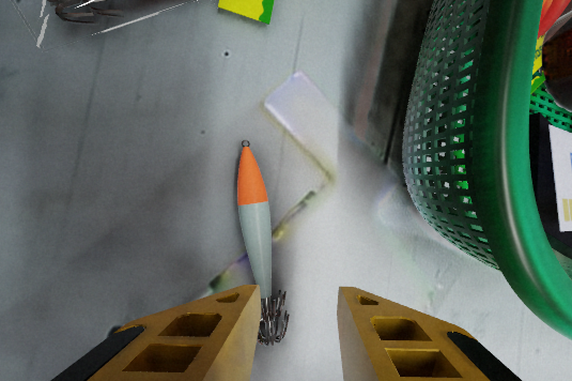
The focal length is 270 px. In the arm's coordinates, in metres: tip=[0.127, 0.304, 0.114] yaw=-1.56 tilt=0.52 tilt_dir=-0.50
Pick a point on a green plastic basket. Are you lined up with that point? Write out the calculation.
Green plastic basket: at (506, 89)
Spot straight below the gripper: (270, 256)
Gap right in the image ≈ 0.058 m
Gap up in the image ≈ 0.067 m
Image right, in the arm's axes = (cos(yaw), sin(yaw)) = (cos(-1.56), sin(-1.56)) = (0.011, -1.000)
Image up, in the arm's axes = (-sin(yaw), cos(yaw)) = (1.000, 0.011)
Move = gap right · image right + gap up · image up = 0.058 · (0.011, -1.000) + 0.067 · (1.000, 0.011) = (0.068, -0.057) m
Goal = tip + move = (0.127, 0.304) + (0.068, -0.057) = (0.195, 0.247) m
Length of the move = √(0.068² + (-0.057)²) = 0.089 m
Lined up (within 0.02 m)? 0.089 ≥ 0.02, so no
